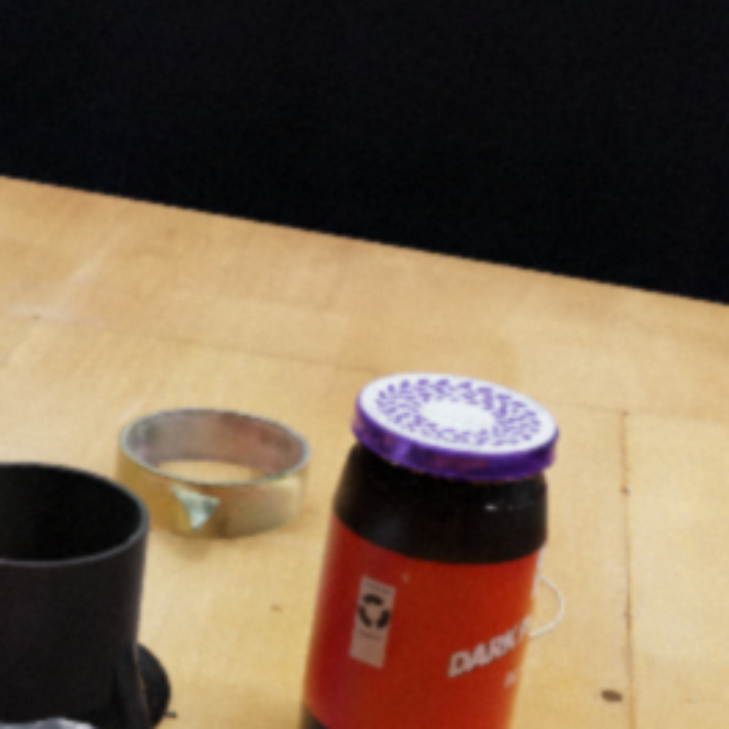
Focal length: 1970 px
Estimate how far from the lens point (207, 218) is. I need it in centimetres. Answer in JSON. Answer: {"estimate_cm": 122.6}
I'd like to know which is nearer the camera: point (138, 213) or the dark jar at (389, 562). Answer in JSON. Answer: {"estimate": "dark jar at (389, 562)"}
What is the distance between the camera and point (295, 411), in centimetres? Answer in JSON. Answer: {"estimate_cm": 95.6}
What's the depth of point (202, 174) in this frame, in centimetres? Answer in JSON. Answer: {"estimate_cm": 129.4}
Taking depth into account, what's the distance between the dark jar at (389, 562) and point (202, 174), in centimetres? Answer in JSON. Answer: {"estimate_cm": 71.7}
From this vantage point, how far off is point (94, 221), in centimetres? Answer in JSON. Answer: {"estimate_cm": 118.8}
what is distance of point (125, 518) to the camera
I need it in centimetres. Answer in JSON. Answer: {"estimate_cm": 69.0}
